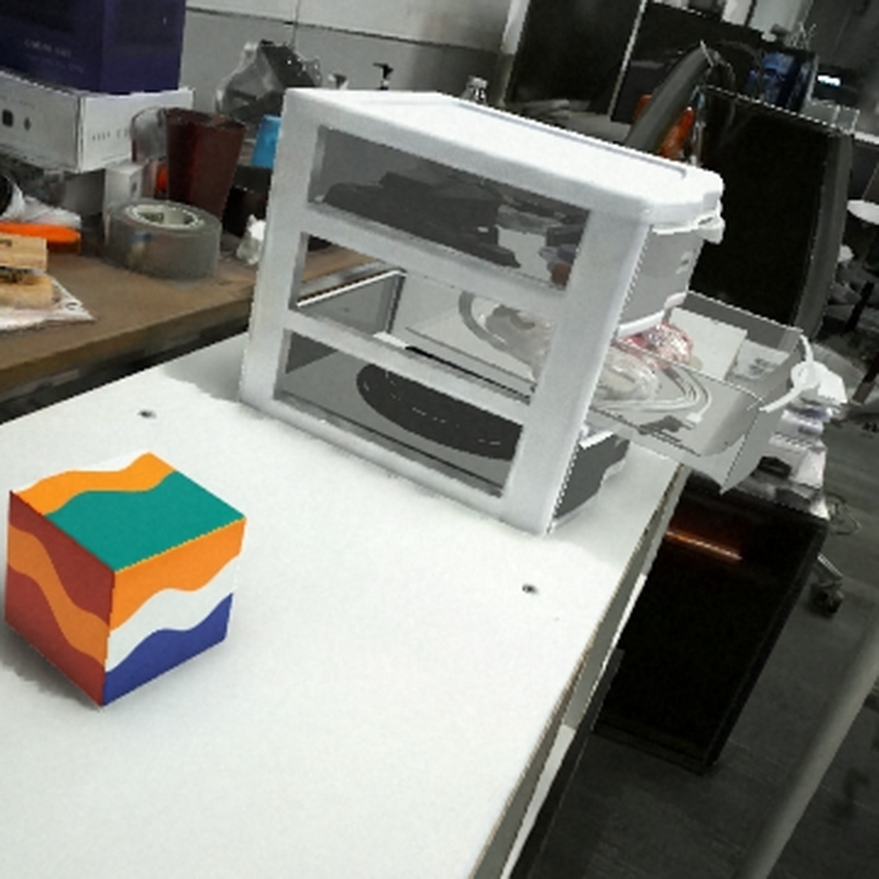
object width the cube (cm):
8.8
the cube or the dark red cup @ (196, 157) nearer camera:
cube
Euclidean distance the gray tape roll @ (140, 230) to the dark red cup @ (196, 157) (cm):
14.2
